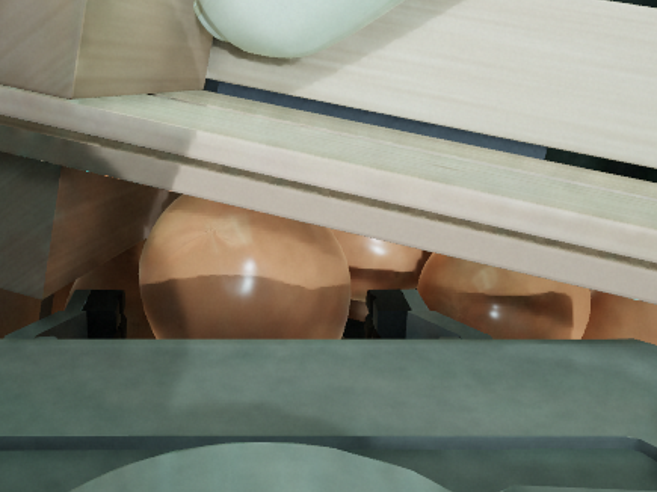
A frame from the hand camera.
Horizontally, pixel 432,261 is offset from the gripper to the right.
